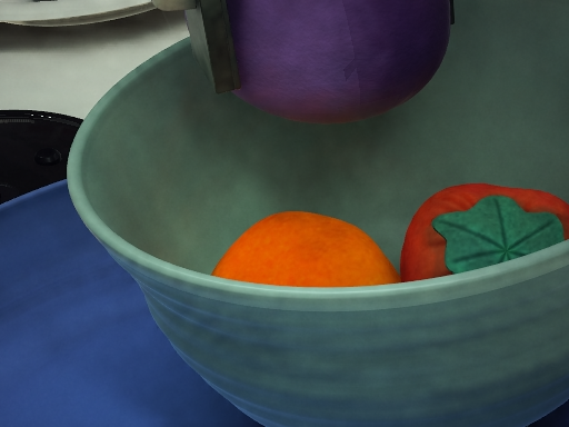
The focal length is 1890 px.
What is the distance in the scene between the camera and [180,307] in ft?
1.496

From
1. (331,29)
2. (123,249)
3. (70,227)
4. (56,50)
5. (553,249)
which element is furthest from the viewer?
(56,50)

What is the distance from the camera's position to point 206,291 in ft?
1.424

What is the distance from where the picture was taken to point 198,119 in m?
0.545

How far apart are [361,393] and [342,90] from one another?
8.4 centimetres

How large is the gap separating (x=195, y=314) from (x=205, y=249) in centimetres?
9.1

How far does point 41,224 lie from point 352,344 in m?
0.189

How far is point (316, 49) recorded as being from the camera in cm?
48.2

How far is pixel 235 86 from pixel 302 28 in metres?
0.030

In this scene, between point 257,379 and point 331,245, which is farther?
point 331,245

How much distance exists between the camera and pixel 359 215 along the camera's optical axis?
1.866ft

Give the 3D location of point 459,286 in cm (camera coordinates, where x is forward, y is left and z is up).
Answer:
(41.8, -3.9, -1.6)

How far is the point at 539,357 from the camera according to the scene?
0.451 meters

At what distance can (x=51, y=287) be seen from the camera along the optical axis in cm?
59.7

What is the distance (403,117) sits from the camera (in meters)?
0.566

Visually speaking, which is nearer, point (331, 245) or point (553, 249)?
point (553, 249)

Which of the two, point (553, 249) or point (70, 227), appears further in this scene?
point (70, 227)

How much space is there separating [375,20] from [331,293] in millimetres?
88

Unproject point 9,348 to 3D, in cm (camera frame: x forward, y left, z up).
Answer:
(57.8, 8.4, -4.1)

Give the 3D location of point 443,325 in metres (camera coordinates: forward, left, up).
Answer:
(0.431, -0.036, -0.025)

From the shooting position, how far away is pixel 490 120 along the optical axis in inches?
22.01

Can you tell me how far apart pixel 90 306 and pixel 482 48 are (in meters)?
0.147

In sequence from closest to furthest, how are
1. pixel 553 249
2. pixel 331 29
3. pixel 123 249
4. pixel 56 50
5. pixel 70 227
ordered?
pixel 553 249 → pixel 123 249 → pixel 331 29 → pixel 70 227 → pixel 56 50
